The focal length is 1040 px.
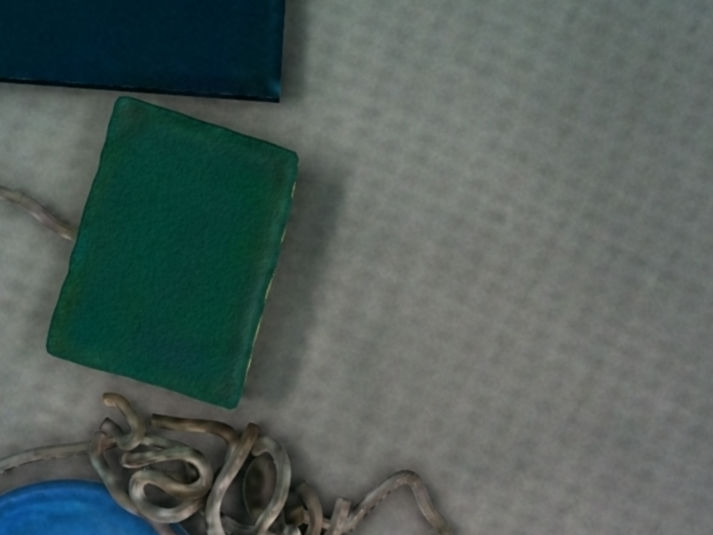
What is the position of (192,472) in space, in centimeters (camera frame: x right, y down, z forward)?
(-5.8, 7.2, 36.6)

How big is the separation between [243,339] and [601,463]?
0.465 feet

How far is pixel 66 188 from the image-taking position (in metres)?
0.37

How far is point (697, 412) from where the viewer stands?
1.263 feet

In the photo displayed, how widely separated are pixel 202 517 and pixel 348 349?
3.13 inches

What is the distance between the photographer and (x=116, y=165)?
0.34 meters

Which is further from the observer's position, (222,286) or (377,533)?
(377,533)

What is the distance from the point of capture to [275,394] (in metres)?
0.37

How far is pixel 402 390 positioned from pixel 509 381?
0.04m

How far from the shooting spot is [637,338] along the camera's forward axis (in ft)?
1.26

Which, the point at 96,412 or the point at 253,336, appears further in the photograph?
the point at 96,412

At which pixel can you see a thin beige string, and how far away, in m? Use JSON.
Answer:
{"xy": [262, 477], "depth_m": 0.359}

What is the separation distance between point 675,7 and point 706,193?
2.72 inches

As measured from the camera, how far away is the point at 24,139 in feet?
1.20

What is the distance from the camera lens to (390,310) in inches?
14.82

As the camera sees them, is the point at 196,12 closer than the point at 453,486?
Yes

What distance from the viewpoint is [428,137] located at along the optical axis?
376mm

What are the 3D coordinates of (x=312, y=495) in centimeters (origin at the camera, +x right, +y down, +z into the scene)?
(-1.5, 8.1, 37.0)
